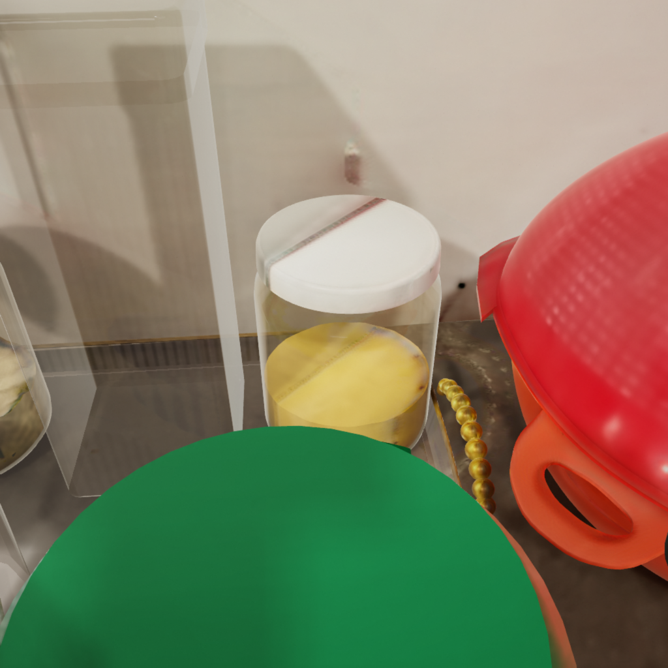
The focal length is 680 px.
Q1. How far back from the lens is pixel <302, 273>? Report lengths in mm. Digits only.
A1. 333

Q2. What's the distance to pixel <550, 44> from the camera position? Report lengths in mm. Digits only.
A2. 412

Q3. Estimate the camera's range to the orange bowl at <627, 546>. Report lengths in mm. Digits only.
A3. 250

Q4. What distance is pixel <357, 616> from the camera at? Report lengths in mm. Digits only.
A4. 67

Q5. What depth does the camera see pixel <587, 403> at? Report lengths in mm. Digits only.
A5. 280

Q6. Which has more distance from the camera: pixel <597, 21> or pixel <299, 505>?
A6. pixel <597, 21>

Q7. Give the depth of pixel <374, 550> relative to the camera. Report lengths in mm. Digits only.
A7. 72

